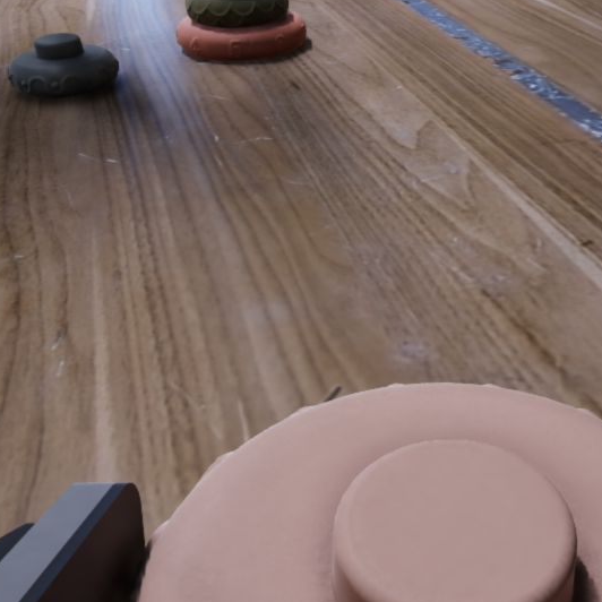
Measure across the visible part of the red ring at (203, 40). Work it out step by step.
Real size ≈ 8.4 cm
Opposite edges: (177, 40), (306, 33)
Size in pixels = √((306 − 177)² + (40 − 33)²) = 129 px
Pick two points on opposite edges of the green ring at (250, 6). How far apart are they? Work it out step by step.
Real size ≈ 6.5 cm
Opposite edges: (186, 10), (288, 4)
Size in pixels = √((288 − 186)² + (10 − 4)²) = 102 px
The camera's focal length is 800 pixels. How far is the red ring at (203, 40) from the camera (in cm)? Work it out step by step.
Depth = focal length × real size / size in pixels = 800 × 8.4 / 129 = 52.1 cm
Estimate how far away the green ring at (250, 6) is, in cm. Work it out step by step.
Depth = focal length × real size / size in pixels = 800 × 6.5 / 102 = 51.0 cm
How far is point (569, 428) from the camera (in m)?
0.108
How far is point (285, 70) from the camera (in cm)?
50.0
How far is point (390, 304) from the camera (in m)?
0.281
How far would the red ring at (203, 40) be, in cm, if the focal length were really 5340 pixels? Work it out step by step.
Depth = focal length × real size / size in pixels = 5340 × 8.4 / 129 = 347.7 cm
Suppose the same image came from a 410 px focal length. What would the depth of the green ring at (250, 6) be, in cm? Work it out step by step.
Depth = focal length × real size / size in pixels = 410 × 6.5 / 102 = 26.1 cm
